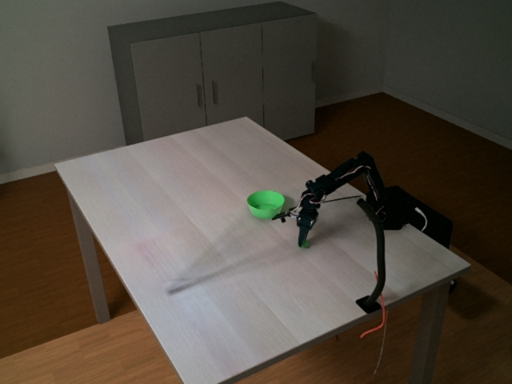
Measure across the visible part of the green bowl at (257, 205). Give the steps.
Real size ≈ 10.6 cm
Edge pixels: (248, 204), (282, 204)
Apparent size = 282 - 248 = 34 px
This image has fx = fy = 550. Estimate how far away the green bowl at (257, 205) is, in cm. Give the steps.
Distance from the camera = focal length × real size / apparent size = 550 × 10.6 / 34 = 171.5 cm
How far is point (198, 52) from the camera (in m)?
3.15
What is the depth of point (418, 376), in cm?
167.7
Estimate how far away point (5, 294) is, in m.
2.51
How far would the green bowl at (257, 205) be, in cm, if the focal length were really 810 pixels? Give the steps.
Distance from the camera = focal length × real size / apparent size = 810 × 10.6 / 34 = 252.5 cm
